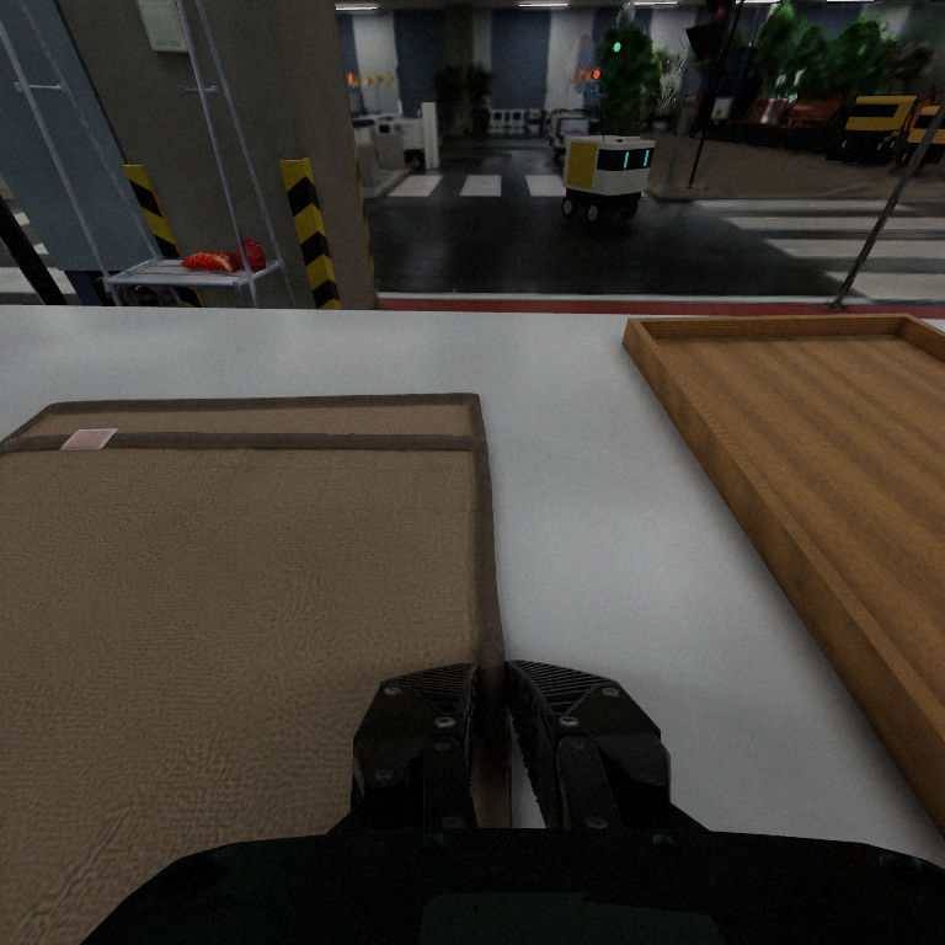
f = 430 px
Report fingertip-to-wooden tray @ 683,326 range.
That's about 0.358 m.

